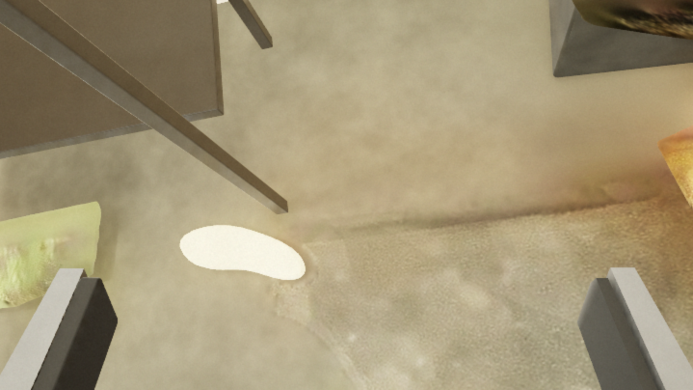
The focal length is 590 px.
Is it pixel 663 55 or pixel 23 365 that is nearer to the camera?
pixel 23 365

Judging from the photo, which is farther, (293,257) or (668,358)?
(293,257)

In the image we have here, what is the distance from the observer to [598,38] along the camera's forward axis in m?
1.15

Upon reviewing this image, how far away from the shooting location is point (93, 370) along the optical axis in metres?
0.10

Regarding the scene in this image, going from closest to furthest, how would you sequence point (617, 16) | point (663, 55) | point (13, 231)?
point (617, 16)
point (663, 55)
point (13, 231)

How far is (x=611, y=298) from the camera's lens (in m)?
0.10

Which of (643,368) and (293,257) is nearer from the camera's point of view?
(643,368)

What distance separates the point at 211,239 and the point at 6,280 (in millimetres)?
484

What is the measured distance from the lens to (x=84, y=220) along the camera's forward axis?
4.480 ft

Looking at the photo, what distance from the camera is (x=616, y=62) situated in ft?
4.12

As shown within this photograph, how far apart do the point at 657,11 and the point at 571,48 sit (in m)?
0.21

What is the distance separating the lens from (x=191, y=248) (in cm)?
134.6

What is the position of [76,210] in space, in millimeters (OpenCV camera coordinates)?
(-628, 37, 1366)

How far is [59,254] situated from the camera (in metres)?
1.34

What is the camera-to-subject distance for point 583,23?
43.25 inches

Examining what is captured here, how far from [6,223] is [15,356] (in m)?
1.52

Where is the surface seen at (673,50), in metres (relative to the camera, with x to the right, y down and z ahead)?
(0.671, -0.296, 1.213)

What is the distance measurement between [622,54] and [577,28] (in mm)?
173

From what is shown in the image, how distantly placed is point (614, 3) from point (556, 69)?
0.33 meters

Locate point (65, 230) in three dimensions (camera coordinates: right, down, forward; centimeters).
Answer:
(-64.7, 8.1, 135.0)

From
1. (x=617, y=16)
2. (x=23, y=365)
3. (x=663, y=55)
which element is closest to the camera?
(x=23, y=365)

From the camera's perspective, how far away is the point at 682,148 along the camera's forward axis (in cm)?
114.4

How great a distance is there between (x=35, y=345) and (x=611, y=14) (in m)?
1.05
